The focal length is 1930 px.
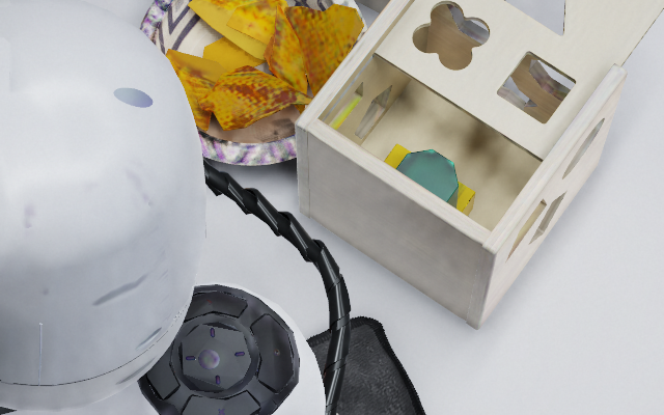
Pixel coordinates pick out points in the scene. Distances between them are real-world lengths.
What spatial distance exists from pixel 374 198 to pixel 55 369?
51.5cm

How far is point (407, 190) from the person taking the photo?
3.565ft

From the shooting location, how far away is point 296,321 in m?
1.207

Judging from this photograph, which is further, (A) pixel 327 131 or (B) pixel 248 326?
(A) pixel 327 131

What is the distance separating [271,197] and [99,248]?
0.673 m

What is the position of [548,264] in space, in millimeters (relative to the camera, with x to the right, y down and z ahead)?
(137, 36, 1220)

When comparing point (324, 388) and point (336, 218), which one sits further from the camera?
point (336, 218)

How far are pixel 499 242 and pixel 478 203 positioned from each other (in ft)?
0.483

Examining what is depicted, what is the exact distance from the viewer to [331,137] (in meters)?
1.099

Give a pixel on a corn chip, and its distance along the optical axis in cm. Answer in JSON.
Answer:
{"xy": [287, 61], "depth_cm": 124.7}

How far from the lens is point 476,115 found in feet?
3.657

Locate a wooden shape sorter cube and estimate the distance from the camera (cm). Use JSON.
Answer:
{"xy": [471, 114], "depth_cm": 111.6}

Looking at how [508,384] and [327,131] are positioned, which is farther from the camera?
[508,384]

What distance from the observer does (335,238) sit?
1.227 meters

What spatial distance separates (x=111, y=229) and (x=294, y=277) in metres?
0.657

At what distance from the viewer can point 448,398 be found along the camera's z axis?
46.80 inches

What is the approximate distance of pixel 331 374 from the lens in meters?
0.925

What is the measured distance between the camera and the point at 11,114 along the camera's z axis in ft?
1.811

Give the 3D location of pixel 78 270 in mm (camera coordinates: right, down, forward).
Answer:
(-75, 19, 568)
